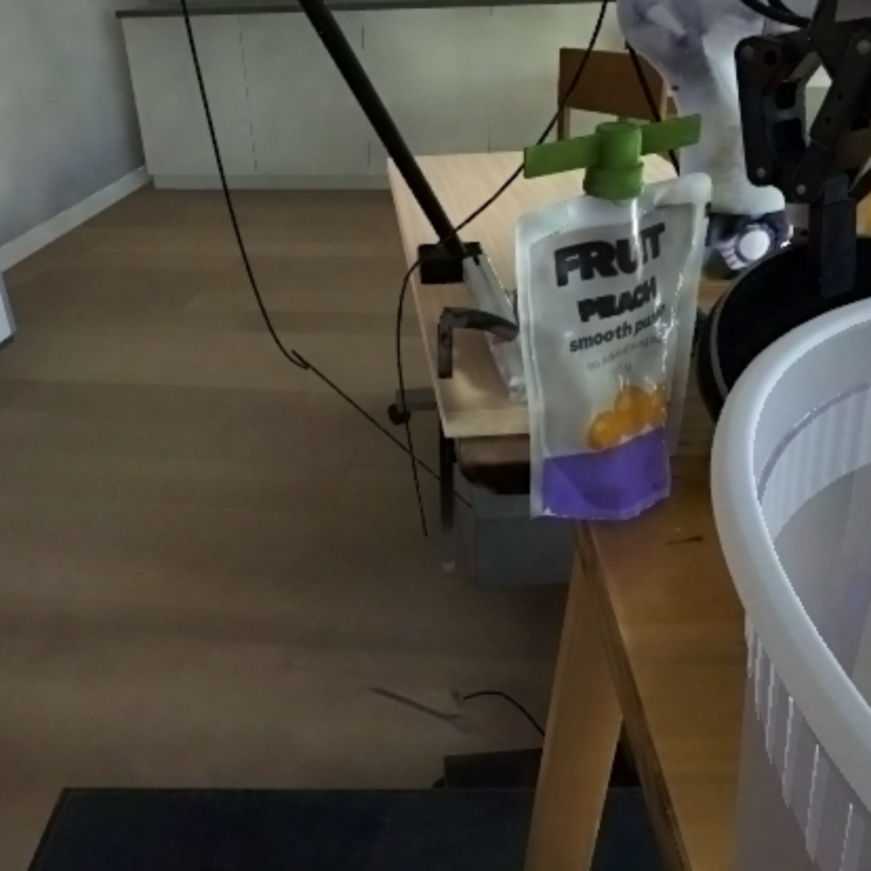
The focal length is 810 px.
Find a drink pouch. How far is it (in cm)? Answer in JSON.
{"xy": [596, 371], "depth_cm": 25.5}
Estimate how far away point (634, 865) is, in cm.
68.9
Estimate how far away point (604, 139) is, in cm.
23.6
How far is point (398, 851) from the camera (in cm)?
70.7
